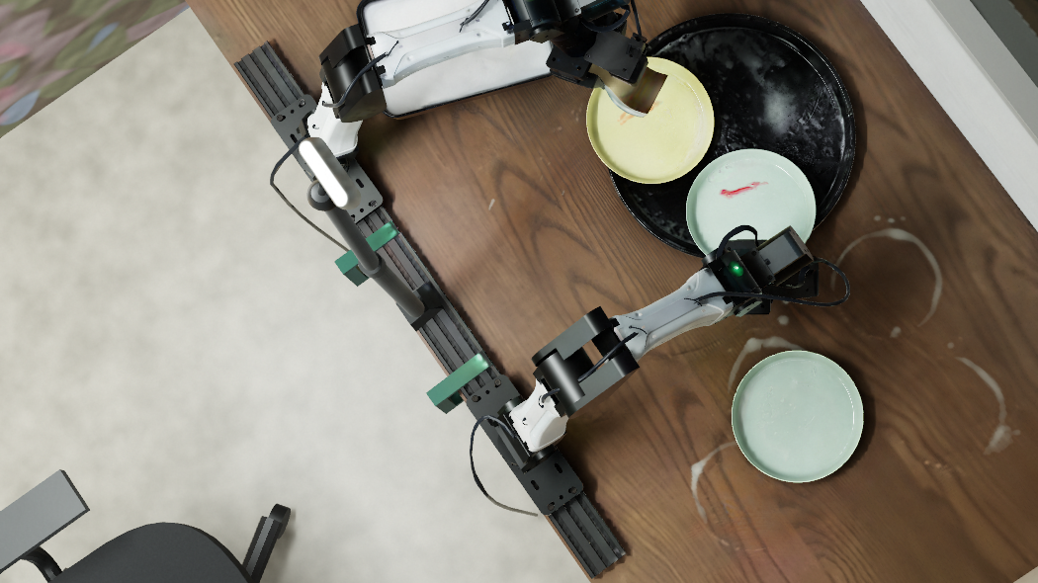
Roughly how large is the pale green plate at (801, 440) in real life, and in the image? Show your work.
Actual size ≈ 18.3 cm
Edge pixels: (797, 350), (797, 482)
Size in the image = 482 - 350 = 132 px
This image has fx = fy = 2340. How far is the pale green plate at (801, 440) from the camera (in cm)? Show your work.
Depth = focal length · actual size / size in the image = 2340 · 18.3 / 132 = 324.4 cm
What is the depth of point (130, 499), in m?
4.05
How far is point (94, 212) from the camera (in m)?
4.15
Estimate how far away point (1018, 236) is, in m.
3.32
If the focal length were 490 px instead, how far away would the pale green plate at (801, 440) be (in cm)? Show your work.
Depth = focal length · actual size / size in the image = 490 · 18.3 / 132 = 67.9 cm
